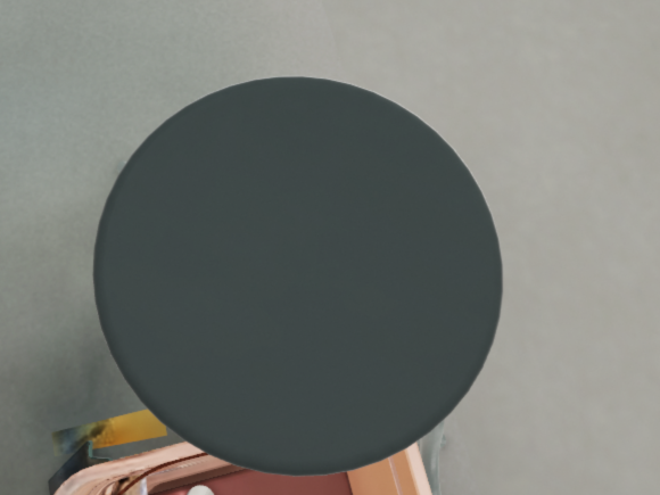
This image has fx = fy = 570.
The real-world width of the stool seen at (343, 341) is close to 29.1 centimetres.
From the viewpoint of this photo, the stool seen at (343, 341) is 39.6 centimetres away.
